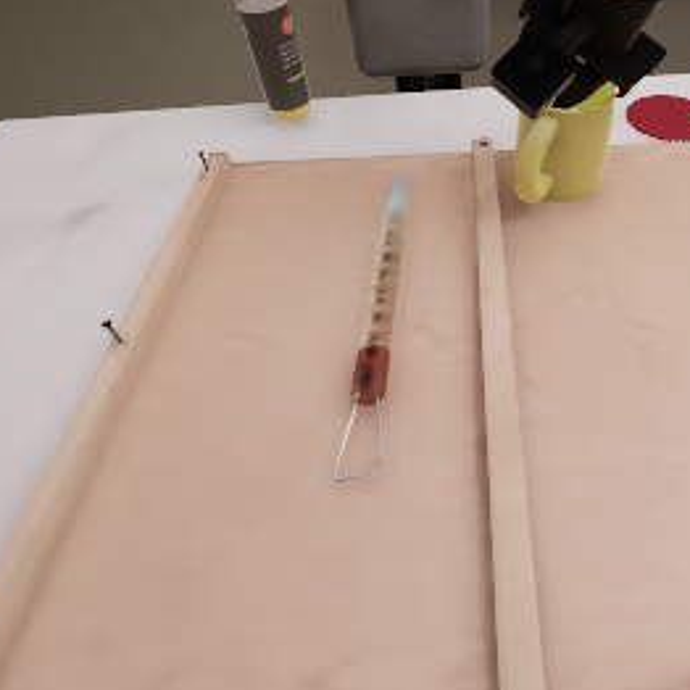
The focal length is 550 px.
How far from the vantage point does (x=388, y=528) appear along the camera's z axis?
0.335 metres

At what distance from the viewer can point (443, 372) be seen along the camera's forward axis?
1.261ft

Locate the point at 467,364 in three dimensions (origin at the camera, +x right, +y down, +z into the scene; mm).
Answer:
(86, 12, 384)

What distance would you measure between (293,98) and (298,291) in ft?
0.865

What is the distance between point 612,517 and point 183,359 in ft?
1.004

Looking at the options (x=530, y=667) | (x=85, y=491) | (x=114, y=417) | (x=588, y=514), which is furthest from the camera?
(x=114, y=417)

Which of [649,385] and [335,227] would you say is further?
[335,227]

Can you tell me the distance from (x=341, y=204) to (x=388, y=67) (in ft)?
0.846

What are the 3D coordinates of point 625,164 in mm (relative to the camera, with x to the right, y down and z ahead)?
(267, -171, 471)

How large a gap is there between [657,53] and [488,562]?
1.191ft

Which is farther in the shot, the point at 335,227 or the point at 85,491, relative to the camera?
the point at 335,227

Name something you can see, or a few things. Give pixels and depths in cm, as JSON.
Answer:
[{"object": "red round coaster", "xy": [675, 117], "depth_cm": 50.3}, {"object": "wooden board", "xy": [572, 583], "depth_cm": 29.8}, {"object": "bottle", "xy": [254, 3], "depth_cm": 50.5}]

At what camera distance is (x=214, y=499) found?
369 mm

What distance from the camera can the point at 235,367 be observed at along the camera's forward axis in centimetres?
42.3

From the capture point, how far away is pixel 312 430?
381 mm

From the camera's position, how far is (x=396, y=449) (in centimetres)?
36.1

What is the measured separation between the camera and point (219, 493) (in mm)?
370

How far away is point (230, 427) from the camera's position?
1.295 ft
